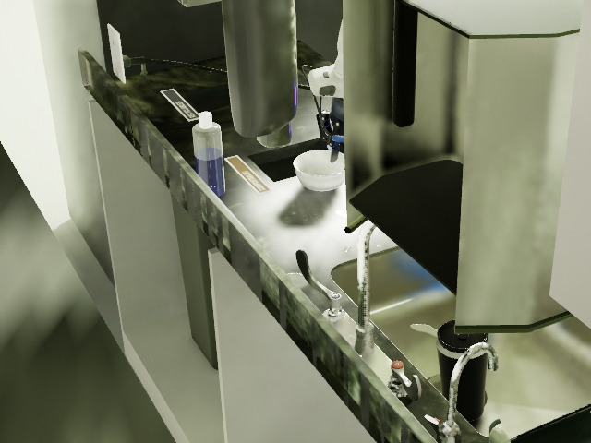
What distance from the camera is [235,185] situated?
220.5cm

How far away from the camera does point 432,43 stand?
55.01 inches

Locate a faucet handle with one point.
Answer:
(302, 266)

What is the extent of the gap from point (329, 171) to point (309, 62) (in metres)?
0.620

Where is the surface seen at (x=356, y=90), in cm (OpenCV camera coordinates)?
(7.9, -16.8, 134.7)

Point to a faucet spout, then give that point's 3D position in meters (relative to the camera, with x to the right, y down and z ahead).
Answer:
(363, 302), at (0.105, 0.125, 1.622)

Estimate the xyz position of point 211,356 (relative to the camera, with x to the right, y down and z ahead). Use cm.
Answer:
(-23.2, 37.1, 287.6)

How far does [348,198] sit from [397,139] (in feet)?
0.376

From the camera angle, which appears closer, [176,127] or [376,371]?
[376,371]

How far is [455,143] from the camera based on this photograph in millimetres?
1479

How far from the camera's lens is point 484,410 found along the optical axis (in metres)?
1.805

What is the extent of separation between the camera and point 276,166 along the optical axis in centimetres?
244.0

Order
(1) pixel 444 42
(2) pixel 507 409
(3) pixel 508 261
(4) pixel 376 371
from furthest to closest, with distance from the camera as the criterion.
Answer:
1. (2) pixel 507 409
2. (4) pixel 376 371
3. (1) pixel 444 42
4. (3) pixel 508 261

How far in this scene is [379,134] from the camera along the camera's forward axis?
1428 millimetres

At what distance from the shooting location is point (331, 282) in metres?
1.886

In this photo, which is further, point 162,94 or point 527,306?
point 162,94

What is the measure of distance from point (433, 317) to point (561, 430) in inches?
26.37

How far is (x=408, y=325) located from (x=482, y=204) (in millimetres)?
896

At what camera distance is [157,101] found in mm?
2575
